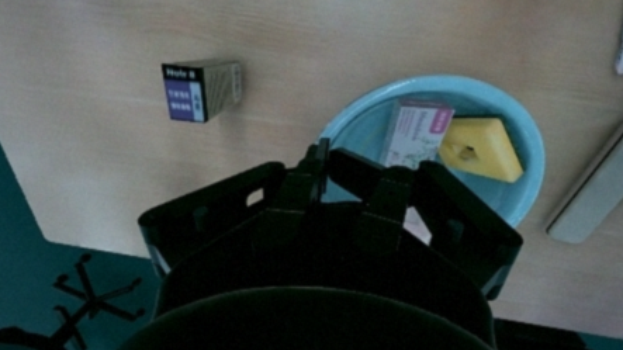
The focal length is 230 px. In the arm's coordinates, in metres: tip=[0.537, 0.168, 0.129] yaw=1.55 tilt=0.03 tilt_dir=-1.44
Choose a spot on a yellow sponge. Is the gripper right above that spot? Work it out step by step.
Yellow sponge: pixel (466, 141)
Going straight down, the gripper lands at: (334, 126)
Offset right in the image ≈ 0.130 m
Offset up in the image ≈ -0.014 m
Image right, in the arm's axes = (cos(yaw), sin(yaw)) = (cos(1.55), sin(1.55)) = (0.021, 1.000)
Image up, in the arm's axes = (-sin(yaw), cos(yaw)) = (-1.000, 0.021)
Move = offset right × image right + offset up × image up = 0.130 × (0.021, 1.000) + (-0.014) × (-1.000, 0.021) = (0.017, 0.130) m
Target = tip + move = (0.537, 0.168) + (0.017, 0.130) = (0.554, 0.298) m
Distance to move = √(0.017² + 0.130²) = 0.131 m
Lined up (within 0.02 m)? 0.131 ≥ 0.02, so no
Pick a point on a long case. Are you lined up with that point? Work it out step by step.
Long case: pixel (608, 182)
Going straight down, the gripper lands at: (334, 126)
Offset right in the image ≈ 0.328 m
Offset up in the image ≈ -0.070 m
Image right, in the arm's axes = (cos(yaw), sin(yaw)) = (cos(1.55), sin(1.55)) = (0.021, 1.000)
Image up, in the arm's axes = (-sin(yaw), cos(yaw)) = (-1.000, 0.021)
Move = offset right × image right + offset up × image up = 0.328 × (0.021, 1.000) + (-0.070) × (-1.000, 0.021) = (0.077, 0.327) m
Target = tip + move = (0.537, 0.168) + (0.077, 0.327) = (0.614, 0.495) m
Distance to move = √(0.077² + 0.327²) = 0.336 m
Lined up (within 0.02 m)? 0.336 ≥ 0.02, so no
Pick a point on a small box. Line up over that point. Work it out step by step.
Small box: pixel (213, 83)
Going straight down, the gripper lands at: (334, 126)
Offset right in the image ≈ -0.114 m
Offset up in the image ≈ 0.034 m
Image right, in the arm's axes = (cos(yaw), sin(yaw)) = (cos(1.55), sin(1.55)) = (0.021, 1.000)
Image up, in the arm's axes = (-sin(yaw), cos(yaw)) = (-1.000, 0.021)
Move = offset right × image right + offset up × image up = -0.114 × (0.021, 1.000) + 0.034 × (-1.000, 0.021) = (-0.036, -0.113) m
Target = tip + move = (0.537, 0.168) + (-0.036, -0.113) = (0.501, 0.055) m
Distance to move = √((-0.036)² + (-0.113)²) = 0.119 m
Lined up before moving (within 0.02 m)? 0.119 ≥ 0.02, so no
